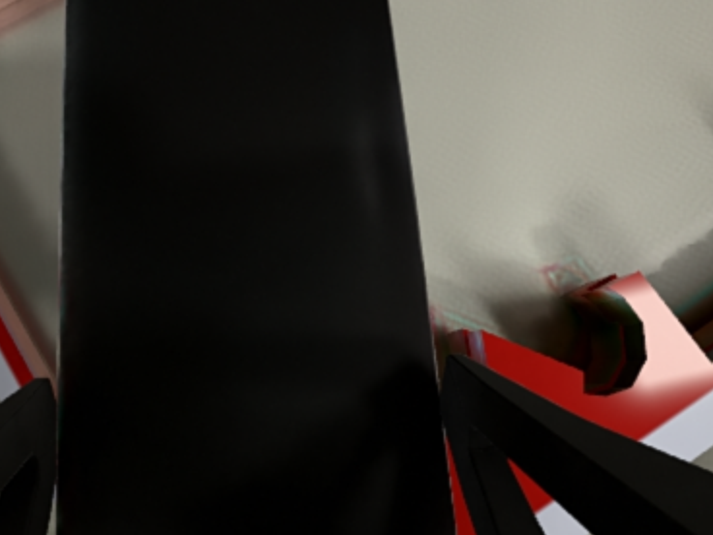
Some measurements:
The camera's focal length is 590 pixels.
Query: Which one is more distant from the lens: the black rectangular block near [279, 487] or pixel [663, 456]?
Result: the black rectangular block near [279, 487]
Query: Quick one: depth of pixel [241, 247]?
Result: approximately 123 millimeters
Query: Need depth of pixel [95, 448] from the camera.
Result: approximately 108 millimeters
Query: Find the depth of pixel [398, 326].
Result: approximately 128 millimeters
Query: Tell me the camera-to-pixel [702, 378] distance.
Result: approximately 193 millimeters
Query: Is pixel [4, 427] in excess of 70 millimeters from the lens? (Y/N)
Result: Y
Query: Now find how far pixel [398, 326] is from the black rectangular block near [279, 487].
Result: approximately 41 millimeters
